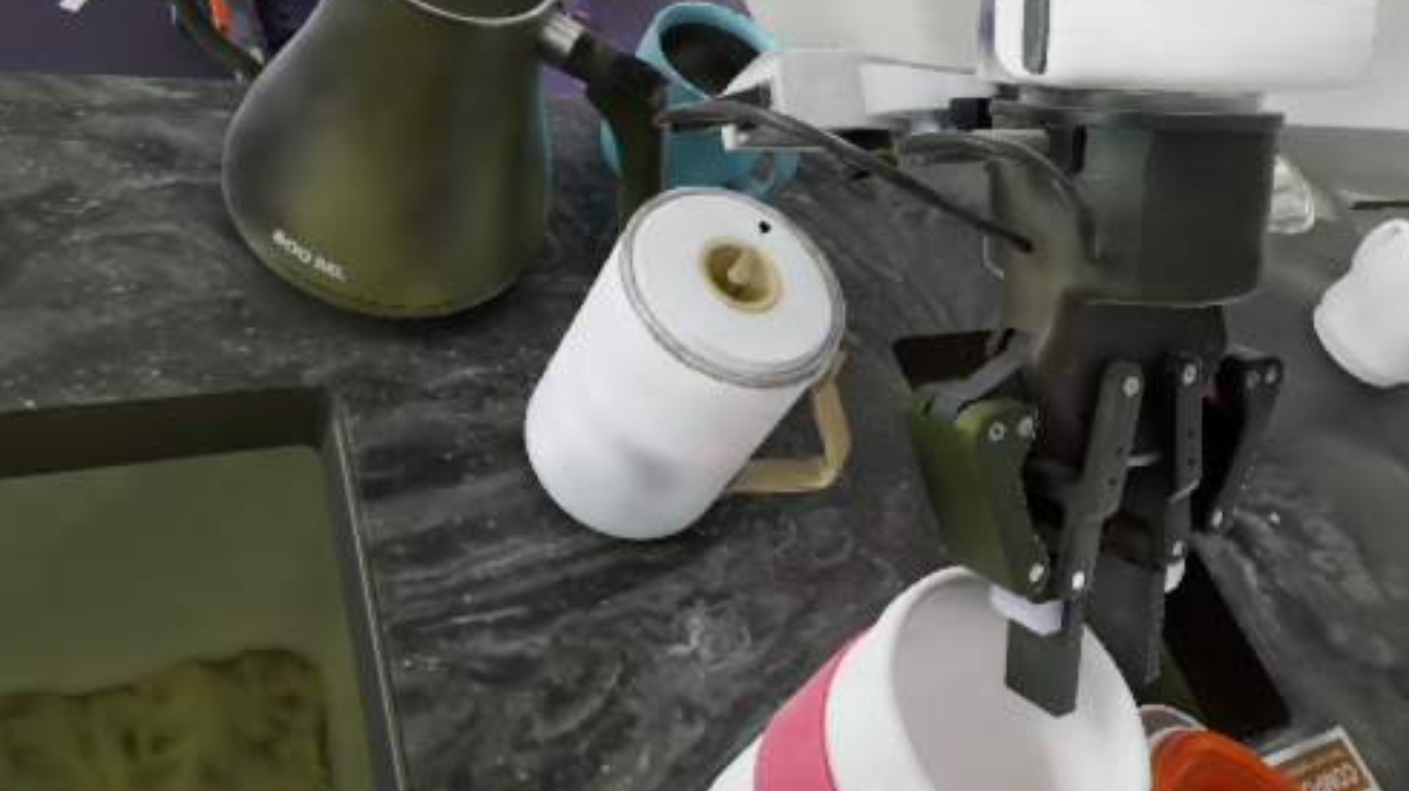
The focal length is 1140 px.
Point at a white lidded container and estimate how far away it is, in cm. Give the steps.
Pixel: (645, 450)
Endpoints: (580, 310), (845, 459)
Size in pixels = sqrt((845 - 580)^2 + (459 - 310)^2) = 304 px
Real size: about 12.1 cm
Depth = focal length * real size / size in pixels = 1140 * 12.1 / 304 = 45.4 cm
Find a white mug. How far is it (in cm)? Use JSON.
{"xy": [1404, 271], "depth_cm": 73.4}
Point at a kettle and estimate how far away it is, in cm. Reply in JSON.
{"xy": [438, 84], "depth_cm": 44.3}
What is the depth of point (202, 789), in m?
0.93
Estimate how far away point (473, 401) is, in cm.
50.8
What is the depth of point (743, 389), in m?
0.41
